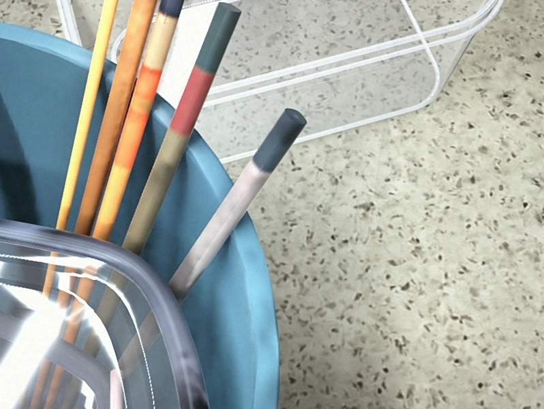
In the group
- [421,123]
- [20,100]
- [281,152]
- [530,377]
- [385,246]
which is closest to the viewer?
[281,152]

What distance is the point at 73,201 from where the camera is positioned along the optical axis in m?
0.330

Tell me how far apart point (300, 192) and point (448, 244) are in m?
0.075

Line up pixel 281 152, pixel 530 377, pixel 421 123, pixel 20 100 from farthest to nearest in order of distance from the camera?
pixel 421 123
pixel 530 377
pixel 20 100
pixel 281 152

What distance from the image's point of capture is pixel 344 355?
13.57 inches

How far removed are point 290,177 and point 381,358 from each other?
99 mm

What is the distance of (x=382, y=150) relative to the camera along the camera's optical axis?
390 millimetres

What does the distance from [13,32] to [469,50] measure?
243mm

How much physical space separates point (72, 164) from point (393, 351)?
0.163 meters

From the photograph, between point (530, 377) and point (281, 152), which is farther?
point (530, 377)

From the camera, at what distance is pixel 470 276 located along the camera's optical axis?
0.361 meters

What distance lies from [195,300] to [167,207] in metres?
0.037

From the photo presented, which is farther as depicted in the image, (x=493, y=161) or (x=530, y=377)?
(x=493, y=161)

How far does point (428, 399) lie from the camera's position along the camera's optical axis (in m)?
0.337

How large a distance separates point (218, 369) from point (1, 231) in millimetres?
89

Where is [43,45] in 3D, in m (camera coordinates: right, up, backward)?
(-0.083, 0.058, -0.279)

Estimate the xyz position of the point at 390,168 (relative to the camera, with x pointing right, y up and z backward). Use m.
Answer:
(0.059, 0.018, -0.385)

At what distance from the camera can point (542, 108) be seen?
1.318ft

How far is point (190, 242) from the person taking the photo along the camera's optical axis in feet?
0.951

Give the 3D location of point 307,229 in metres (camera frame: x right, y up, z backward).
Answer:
(0.017, -0.012, -0.371)

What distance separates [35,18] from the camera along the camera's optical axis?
0.423 m

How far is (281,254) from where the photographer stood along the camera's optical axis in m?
0.365

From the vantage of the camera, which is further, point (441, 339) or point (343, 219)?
point (343, 219)
